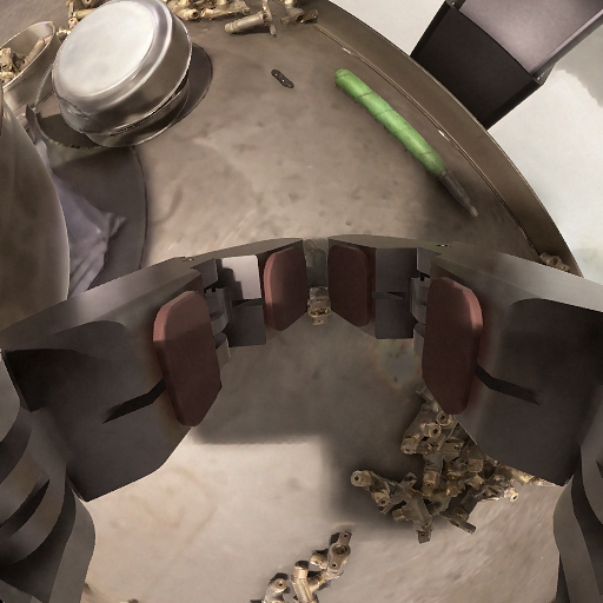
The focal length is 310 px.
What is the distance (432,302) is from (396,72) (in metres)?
0.251

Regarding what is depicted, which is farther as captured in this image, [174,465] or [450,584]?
[450,584]

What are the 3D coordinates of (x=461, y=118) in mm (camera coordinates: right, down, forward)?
(132, -152, 201)

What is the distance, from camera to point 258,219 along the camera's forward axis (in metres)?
0.189

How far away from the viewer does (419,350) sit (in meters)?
0.096

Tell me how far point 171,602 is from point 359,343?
10.49 inches

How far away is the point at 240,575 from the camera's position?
6.46 inches

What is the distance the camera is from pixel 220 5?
0.182 meters

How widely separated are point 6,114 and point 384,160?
0.232 meters

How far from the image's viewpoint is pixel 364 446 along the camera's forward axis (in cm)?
18.7

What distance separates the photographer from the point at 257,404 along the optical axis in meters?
0.179

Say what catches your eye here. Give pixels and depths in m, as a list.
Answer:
- deep metal cover [110, 41]: 0.114 m
- metal fitting [383, 489]: 0.168 m
- brass valve [337, 560]: 0.151 m

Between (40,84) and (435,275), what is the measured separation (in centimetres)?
32.7

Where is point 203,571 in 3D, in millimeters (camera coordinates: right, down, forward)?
(-73, 201, 160)

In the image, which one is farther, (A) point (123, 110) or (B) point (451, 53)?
(B) point (451, 53)

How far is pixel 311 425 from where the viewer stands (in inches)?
7.21

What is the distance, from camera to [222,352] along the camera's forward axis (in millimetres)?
99

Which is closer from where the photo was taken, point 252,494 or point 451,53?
point 252,494
